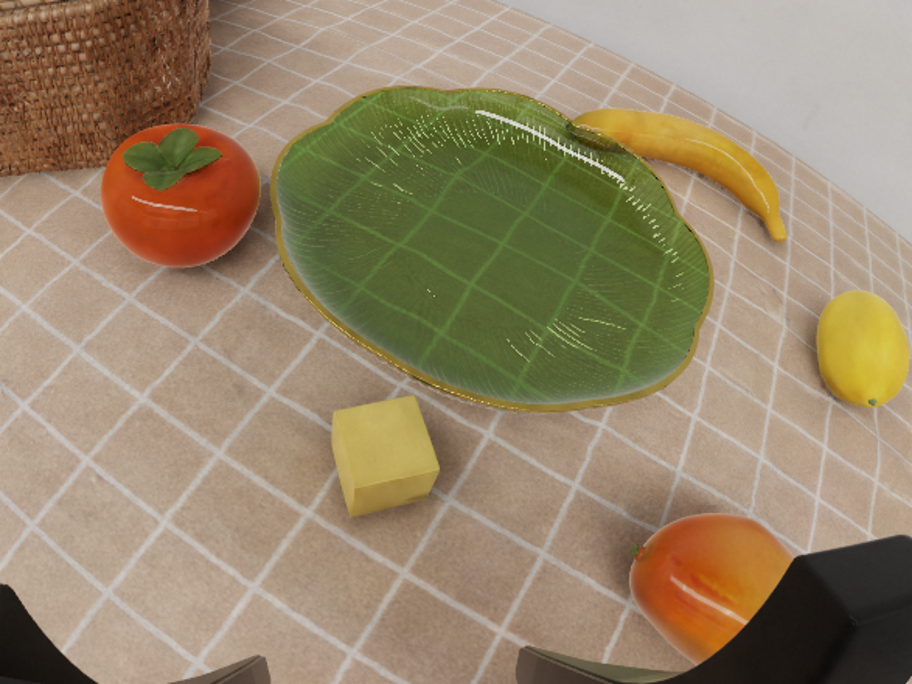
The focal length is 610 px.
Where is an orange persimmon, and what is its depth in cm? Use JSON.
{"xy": [199, 168], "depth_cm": 26.7}
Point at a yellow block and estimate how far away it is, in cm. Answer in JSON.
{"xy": [373, 442], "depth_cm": 23.5}
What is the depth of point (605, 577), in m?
0.253
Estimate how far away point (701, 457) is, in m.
0.293
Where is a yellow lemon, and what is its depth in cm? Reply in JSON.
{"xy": [867, 333], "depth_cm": 29.2}
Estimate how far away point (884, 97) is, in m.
0.404
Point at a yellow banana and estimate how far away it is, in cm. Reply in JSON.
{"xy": [693, 153], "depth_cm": 41.0}
